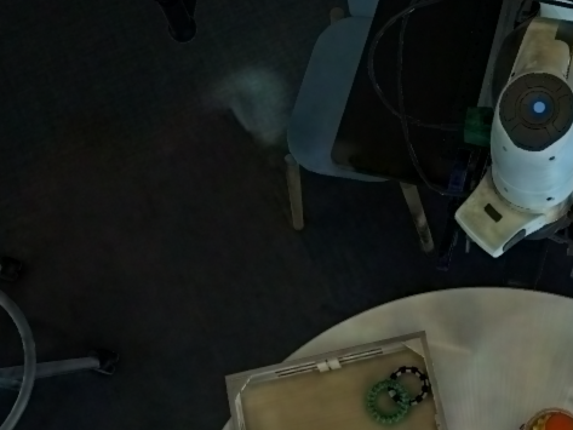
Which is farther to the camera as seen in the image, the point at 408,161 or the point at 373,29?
the point at 373,29

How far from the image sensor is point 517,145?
0.90m

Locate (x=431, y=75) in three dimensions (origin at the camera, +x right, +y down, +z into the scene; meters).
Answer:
(0.240, -0.229, 1.644)

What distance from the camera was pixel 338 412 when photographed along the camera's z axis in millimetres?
1465

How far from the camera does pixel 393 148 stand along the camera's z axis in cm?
160.1

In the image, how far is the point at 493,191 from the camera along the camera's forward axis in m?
1.02

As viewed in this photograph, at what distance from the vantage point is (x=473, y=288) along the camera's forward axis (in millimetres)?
1510

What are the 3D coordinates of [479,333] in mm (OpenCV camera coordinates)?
(290, 178, 1481)

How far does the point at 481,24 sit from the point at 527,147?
2.658ft

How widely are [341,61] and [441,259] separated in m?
0.95

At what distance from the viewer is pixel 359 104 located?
164.2cm

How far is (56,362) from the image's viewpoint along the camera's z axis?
2.59m

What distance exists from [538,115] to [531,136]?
20 mm

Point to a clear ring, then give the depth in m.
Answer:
(533, 419), 1.296 m

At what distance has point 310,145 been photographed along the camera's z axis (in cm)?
234.7

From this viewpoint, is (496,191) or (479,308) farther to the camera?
(479,308)

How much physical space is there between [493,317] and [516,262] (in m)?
0.60

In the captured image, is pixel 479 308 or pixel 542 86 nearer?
pixel 542 86
